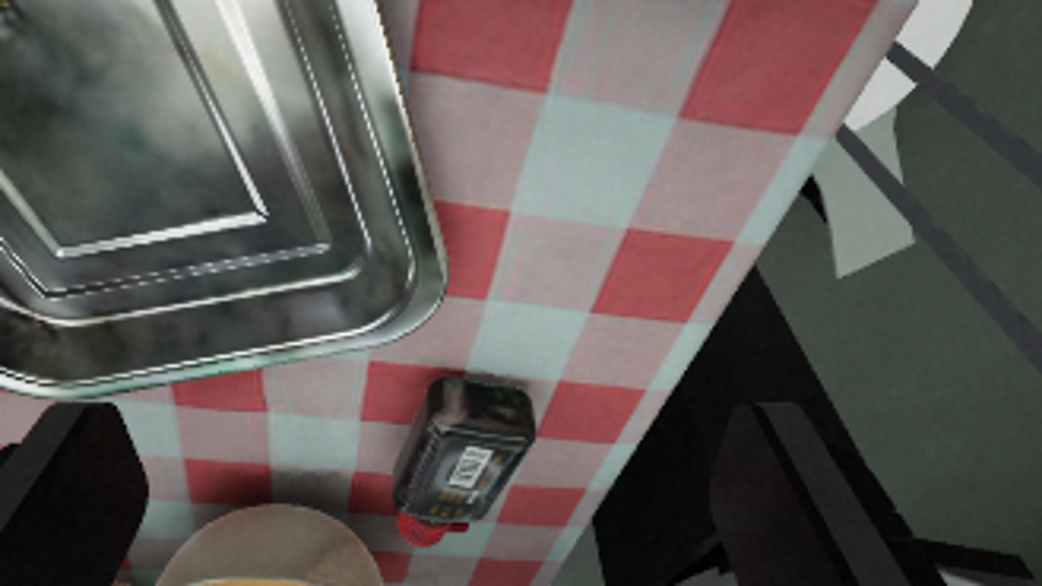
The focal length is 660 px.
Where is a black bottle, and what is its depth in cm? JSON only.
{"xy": [482, 448], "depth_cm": 26.5}
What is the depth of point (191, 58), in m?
0.178
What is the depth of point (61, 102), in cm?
18.6
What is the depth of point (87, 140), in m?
0.194
